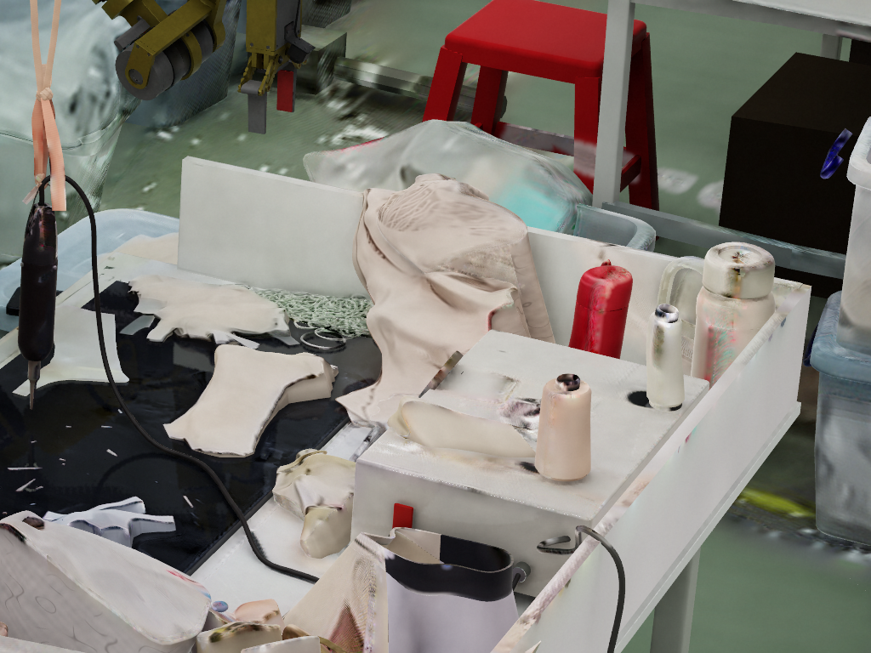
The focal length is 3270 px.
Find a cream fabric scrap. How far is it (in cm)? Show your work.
Pixel: (446, 431)
Edges: (458, 449), (468, 414)
Span in the image = √((468 - 458)² + (449 - 414)²) = 36 px
Physical span ≈ 4.0 cm
Distance from the camera = focal length · physical span / span in the image = 3270 · 4.0 / 36 = 363.3 cm
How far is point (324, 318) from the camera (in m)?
4.079
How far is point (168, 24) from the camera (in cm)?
426.5
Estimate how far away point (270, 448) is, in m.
3.741
